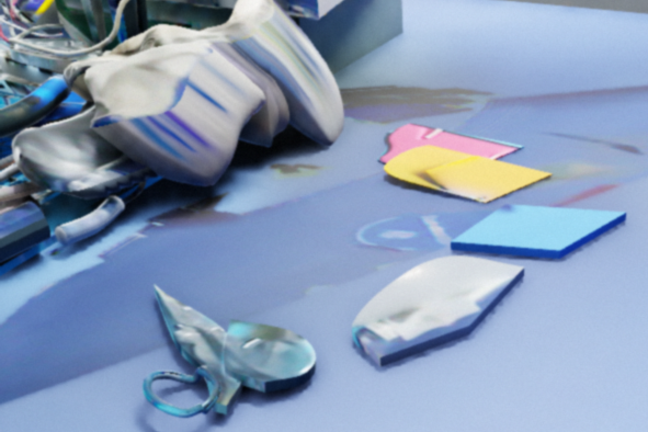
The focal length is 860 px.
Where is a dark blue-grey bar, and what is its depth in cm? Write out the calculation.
Location: (22, 224)
Edge pixels: (8, 210), (27, 249)
Span in pixels = sqrt((27 - 8)**2 + (249 - 210)**2) = 43 px
Real span ~ 1.7 cm
Distance = focal length * real span / span in pixels = 860 * 1.7 / 43 = 34.0 cm
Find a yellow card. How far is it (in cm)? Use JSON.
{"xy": [482, 186], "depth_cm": 40.8}
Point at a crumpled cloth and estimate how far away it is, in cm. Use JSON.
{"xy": [207, 99], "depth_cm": 40.0}
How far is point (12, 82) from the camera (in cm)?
51.8
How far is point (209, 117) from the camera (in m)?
0.399
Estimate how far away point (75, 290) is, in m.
0.342
